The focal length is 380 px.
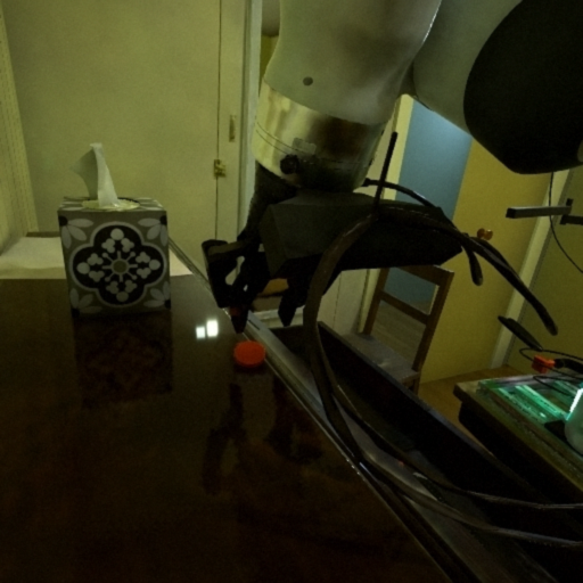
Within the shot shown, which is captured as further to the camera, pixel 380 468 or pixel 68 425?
pixel 68 425

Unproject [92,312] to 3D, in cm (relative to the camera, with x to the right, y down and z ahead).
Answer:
(-23.9, 2.5, 45.3)

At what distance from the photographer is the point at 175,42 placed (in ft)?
3.824

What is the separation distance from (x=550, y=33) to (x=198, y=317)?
0.420 meters

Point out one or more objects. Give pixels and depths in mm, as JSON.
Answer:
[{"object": "patterned tissue box", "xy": [129, 229], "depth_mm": 439}, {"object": "orange disc", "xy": [255, 352], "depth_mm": 390}, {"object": "chair", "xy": [407, 375], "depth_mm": 1536}]

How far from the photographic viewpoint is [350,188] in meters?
0.261

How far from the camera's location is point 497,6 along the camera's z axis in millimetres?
192

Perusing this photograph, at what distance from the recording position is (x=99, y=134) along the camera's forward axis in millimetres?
1173

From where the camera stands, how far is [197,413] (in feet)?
1.014

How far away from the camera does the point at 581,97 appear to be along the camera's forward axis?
0.173 m

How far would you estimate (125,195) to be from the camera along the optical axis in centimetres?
126.6

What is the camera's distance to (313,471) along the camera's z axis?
0.262 m

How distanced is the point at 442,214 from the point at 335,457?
0.191 m

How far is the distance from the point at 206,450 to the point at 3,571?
12.0cm

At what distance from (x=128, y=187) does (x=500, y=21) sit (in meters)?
1.271

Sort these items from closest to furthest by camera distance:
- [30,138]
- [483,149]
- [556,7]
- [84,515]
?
[556,7] → [84,515] → [30,138] → [483,149]

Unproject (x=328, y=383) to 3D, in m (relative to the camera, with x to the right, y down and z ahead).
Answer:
(0.019, 0.047, 0.195)

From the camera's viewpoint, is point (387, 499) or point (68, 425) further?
point (68, 425)
